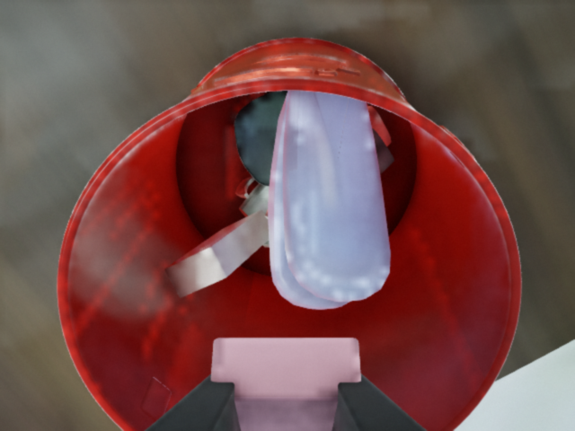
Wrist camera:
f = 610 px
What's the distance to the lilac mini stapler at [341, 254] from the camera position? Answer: 6 inches
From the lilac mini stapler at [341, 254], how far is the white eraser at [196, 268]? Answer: 2 inches
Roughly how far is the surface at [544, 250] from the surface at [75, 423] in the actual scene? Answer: 9 inches
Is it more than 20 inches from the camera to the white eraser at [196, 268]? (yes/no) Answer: no
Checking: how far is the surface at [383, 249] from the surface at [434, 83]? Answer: 4 inches
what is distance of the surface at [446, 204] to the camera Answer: 7 inches
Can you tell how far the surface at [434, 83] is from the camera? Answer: 9 inches
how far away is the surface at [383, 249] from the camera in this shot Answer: 6 inches
